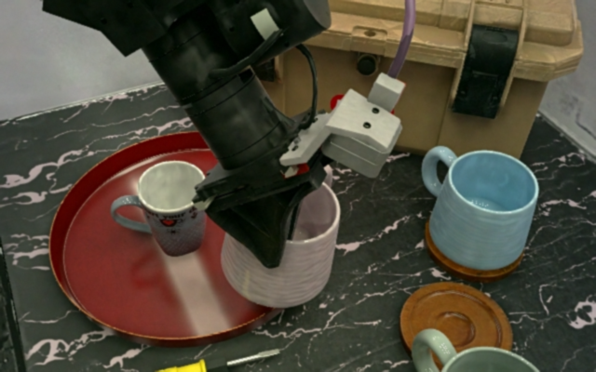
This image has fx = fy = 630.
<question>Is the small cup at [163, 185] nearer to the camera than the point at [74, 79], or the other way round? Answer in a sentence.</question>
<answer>Of the point at [74, 79] and the small cup at [163, 185], the one in front from the camera's view is the small cup at [163, 185].</answer>
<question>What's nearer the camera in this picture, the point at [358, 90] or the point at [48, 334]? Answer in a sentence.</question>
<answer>Of the point at [358, 90] and the point at [48, 334], the one in front from the camera's view is the point at [48, 334].</answer>
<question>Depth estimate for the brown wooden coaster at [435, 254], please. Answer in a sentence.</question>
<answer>Along the camera's viewing axis, the brown wooden coaster at [435, 254] is 688 millimetres out.</answer>
